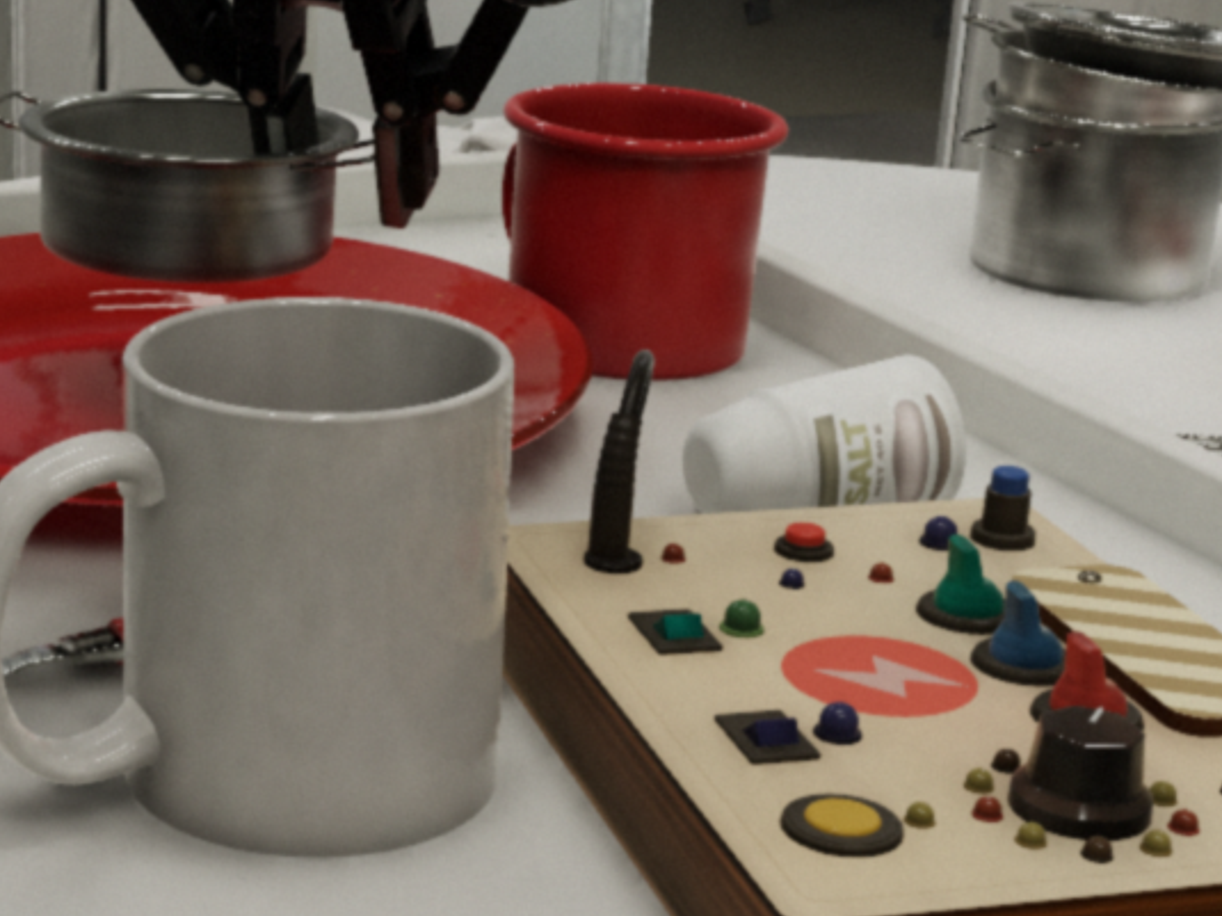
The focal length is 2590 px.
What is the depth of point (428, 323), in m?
0.565
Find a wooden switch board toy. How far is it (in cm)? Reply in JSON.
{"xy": [841, 873], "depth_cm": 47.3}
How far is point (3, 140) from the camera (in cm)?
191.7
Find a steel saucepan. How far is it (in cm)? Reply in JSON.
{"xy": [1067, 92], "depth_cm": 94.5}
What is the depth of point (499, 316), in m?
0.828
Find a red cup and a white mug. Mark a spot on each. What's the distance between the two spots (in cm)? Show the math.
Red cup: pixel (674, 181), depth ≈ 81.0 cm
White mug: pixel (352, 542), depth ≈ 50.9 cm
Gap across the image ≈ 14.8 cm
Depth gap = 81.0 - 50.9 = 30.1 cm
Distance = √(gap across the image² + depth gap²) = √(14.8² + 30.1²) = 33.5 cm
